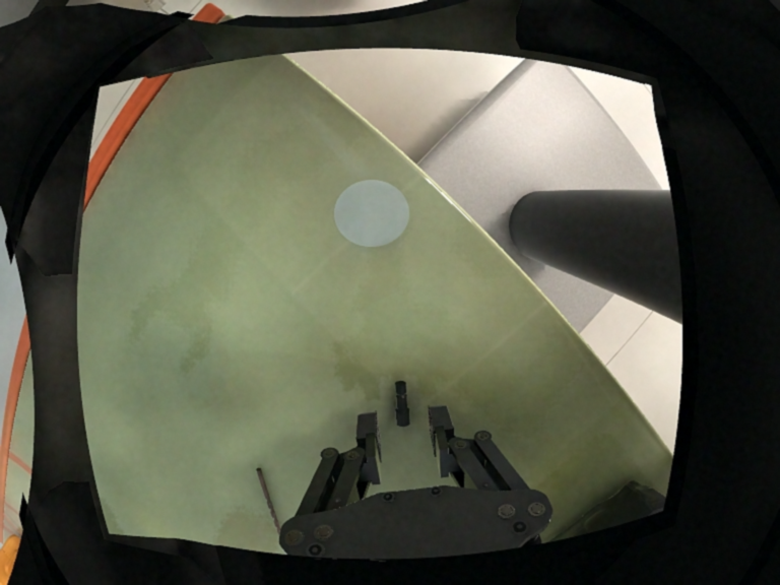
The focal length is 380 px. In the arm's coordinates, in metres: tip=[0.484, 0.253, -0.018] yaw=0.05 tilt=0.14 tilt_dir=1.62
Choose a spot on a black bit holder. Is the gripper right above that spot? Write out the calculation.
Black bit holder: pixel (401, 415)
Going straight down, the gripper lands at: (401, 407)
Gap right in the image ≈ 0.000 m
Gap up in the image ≈ -0.005 m
Image right, in the arm's axes = (cos(yaw), sin(yaw)) = (cos(0.05), sin(0.05)) = (0.999, 0.050)
Image up, in the arm's axes = (-sin(yaw), cos(yaw)) = (-0.050, 0.999)
Move = gap right × image right + gap up × image up = 0.000 × (0.999, 0.050) + (-0.005) × (-0.050, 0.999) = (0.000, -0.005) m
New position = tip + move = (0.484, 0.253) + (0.000, -0.005) = (0.484, 0.248) m
Length of the move = √(0.000² + (-0.005)²) = 0.005 m
Lined up (within 0.02 m)? 0.005 < 0.02, so yes
